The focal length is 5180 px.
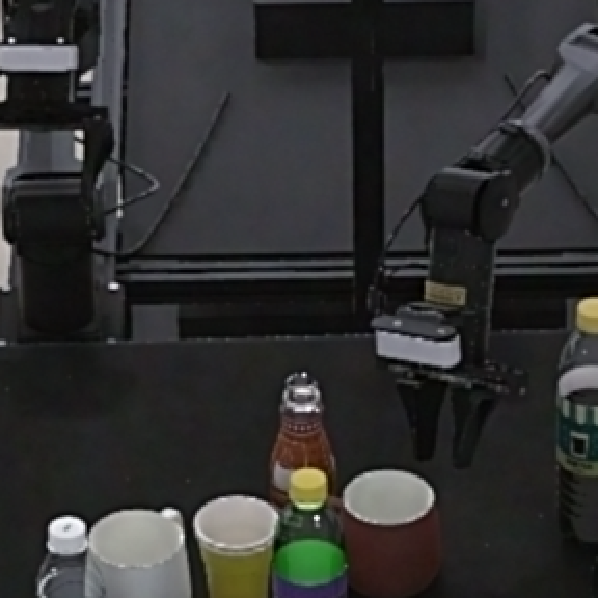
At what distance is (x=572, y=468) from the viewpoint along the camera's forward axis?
4550 millimetres

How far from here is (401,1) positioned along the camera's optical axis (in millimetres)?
5358

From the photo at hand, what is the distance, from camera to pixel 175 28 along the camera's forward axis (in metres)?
5.452

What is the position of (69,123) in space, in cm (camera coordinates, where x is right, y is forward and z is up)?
(-21.1, 475.7, 16.1)

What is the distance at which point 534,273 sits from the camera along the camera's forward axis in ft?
16.654

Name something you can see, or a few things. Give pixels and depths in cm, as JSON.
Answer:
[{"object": "red cup", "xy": [389, 565], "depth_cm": 450.5}, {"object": "cola bottle", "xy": [590, 486], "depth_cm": 455.5}, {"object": "green soda bottle", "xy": [297, 572], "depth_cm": 430.0}]

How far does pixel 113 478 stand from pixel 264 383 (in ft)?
0.657

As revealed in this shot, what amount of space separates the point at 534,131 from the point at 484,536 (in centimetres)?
37.6

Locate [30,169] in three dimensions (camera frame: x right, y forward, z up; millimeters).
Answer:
(-254, 4895, 123)

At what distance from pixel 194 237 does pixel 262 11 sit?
34.3 cm

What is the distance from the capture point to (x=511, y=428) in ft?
15.581

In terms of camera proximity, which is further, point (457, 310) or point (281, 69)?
point (281, 69)

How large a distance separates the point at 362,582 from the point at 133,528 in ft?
0.672

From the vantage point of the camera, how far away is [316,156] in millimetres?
5243

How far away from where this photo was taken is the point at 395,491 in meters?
4.562

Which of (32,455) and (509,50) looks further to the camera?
(509,50)

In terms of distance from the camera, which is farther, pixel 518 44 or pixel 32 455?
pixel 518 44

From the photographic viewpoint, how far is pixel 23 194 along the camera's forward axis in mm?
4847
